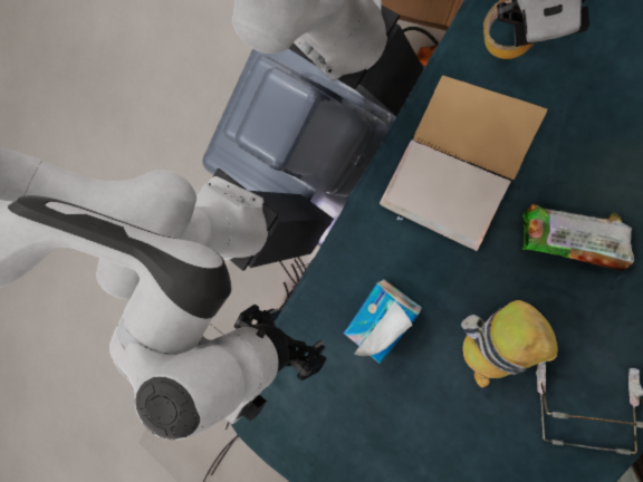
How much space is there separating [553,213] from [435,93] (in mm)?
326

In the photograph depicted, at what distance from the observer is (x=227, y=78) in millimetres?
1948

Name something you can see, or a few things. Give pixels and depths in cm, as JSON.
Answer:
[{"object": "white tissue", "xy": [400, 319], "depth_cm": 88.9}, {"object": "yellow plush toy", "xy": [489, 355], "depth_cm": 83.1}, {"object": "metal wire stand", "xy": [637, 391], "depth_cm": 79.5}, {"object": "notebook", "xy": [448, 203], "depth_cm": 92.5}]

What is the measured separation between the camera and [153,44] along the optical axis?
2.08 meters

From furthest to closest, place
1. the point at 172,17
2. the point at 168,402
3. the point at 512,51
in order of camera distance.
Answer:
the point at 172,17 > the point at 512,51 > the point at 168,402

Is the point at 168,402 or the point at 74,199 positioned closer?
the point at 168,402

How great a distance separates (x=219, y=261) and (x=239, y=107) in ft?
2.54

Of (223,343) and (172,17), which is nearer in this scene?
(223,343)

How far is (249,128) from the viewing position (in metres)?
1.06

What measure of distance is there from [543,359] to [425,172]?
412 mm

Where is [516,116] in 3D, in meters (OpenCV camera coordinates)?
(0.370, -0.237, 0.876)

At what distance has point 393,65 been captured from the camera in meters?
1.05

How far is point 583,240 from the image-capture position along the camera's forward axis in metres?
0.82

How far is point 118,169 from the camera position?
220.6cm

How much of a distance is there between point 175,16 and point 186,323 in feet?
6.42

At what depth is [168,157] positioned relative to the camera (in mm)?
2091

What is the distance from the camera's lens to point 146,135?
212.9 cm

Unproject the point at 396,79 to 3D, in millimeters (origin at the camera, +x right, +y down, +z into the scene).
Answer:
(186, -400, 1128)
